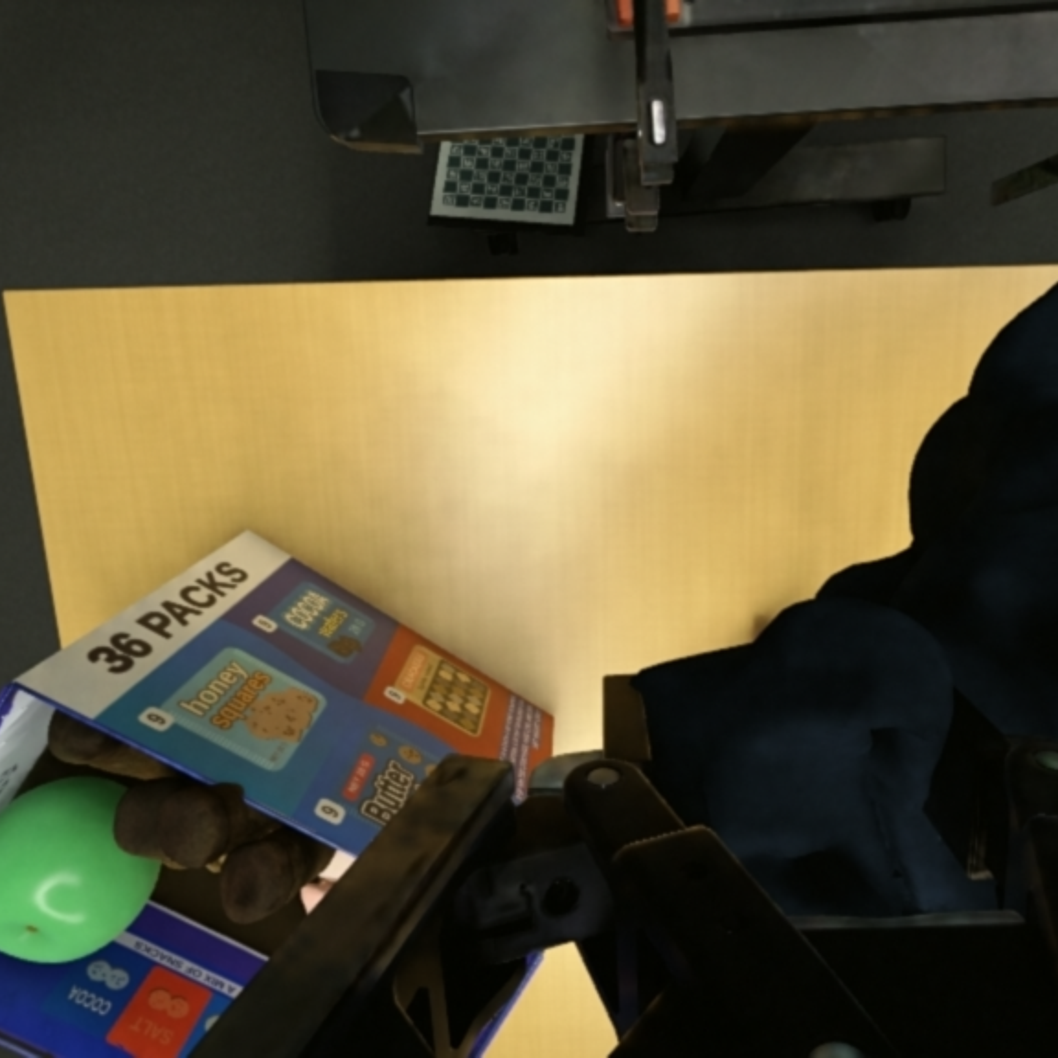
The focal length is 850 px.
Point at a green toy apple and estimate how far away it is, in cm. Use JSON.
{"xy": [63, 891], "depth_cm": 36.2}
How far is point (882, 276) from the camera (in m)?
0.507
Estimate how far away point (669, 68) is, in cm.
36.5
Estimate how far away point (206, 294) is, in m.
0.514
